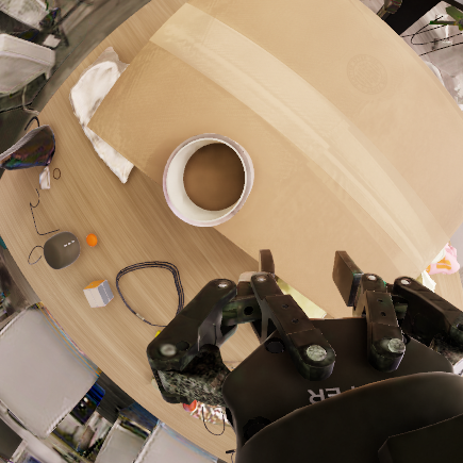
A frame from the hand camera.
Question: The spot at (366, 51) — how much sideways and how much up or down to line up?
A. 3.7 inches left and 8.0 inches down
B. 3.7 inches left and 8.0 inches up
C. 3.7 inches right and 8.0 inches up
D. 3.7 inches right and 8.0 inches down
Answer: C

Question: The spot at (246, 26) — left of the gripper or not?
A. No
B. Yes
Answer: B

Question: The gripper tips — how far from the spot at (187, 169)?
A. 7.1 inches
B. 14.2 inches
Answer: A

Question: How much reach is still needed along the approach axis to get level with the spot at (246, 26)?
A. 5.3 inches
B. 1.9 inches
C. 1.1 inches
D. 3.1 inches
Answer: A

